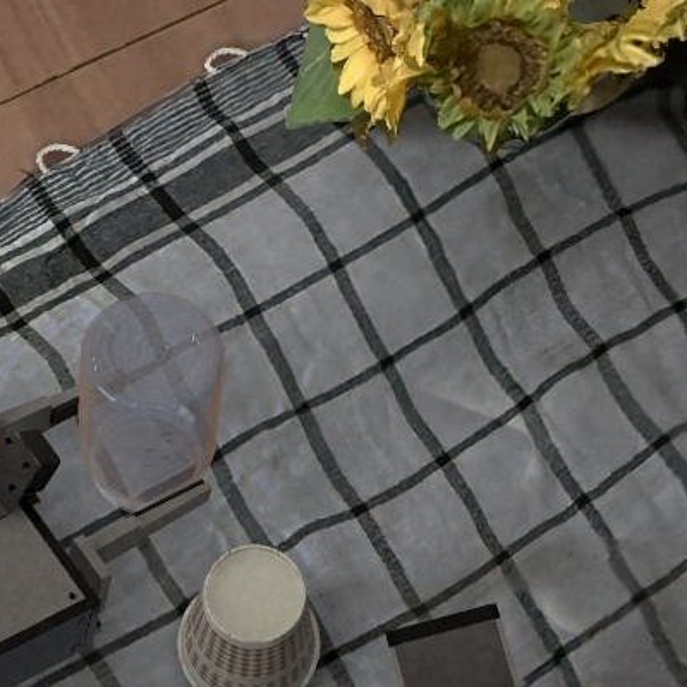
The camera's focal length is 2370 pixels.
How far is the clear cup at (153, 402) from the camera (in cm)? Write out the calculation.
Physical span ≈ 7.0 cm
Edges: (79, 402), (221, 402)
Span in the image = 221 - 79 = 142 px
Depth = focal length · physical span / span in the image = 2370 · 7.0 / 142 = 116.8 cm
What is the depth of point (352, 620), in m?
1.238
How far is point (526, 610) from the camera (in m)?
1.242
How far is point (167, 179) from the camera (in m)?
1.328
